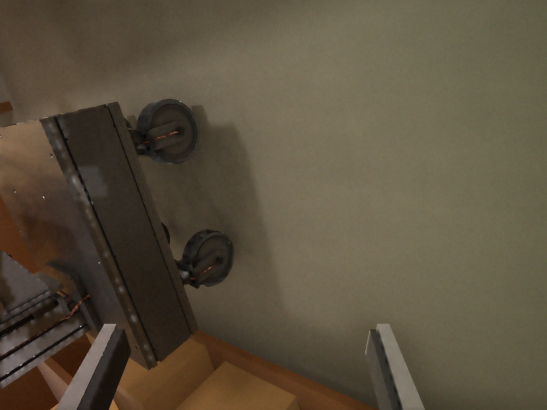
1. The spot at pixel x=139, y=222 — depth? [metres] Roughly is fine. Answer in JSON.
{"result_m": 0.73}
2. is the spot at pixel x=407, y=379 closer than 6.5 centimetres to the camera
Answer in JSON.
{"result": false}
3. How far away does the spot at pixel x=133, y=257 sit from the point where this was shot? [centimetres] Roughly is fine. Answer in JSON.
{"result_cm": 72}
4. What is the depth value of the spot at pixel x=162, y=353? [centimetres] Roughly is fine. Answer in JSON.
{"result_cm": 79}
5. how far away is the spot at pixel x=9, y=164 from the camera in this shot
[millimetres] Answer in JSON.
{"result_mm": 794}
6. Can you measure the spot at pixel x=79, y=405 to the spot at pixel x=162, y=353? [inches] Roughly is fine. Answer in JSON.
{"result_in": 30}
